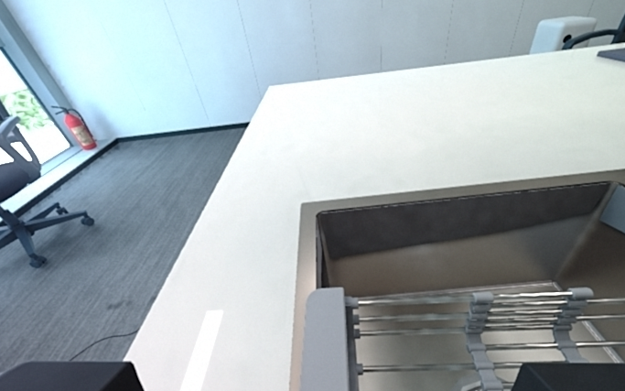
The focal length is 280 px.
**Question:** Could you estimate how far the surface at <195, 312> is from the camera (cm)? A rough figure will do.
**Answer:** 27 cm or so.

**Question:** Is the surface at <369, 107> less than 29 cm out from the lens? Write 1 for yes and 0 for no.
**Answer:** 0

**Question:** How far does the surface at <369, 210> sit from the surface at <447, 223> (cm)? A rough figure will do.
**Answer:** The distance is about 12 cm.

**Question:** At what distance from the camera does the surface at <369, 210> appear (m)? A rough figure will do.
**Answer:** Around 0.36 m.

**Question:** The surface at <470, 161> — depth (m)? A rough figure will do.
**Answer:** About 0.42 m.

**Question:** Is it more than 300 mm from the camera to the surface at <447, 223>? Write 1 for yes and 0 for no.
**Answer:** 1

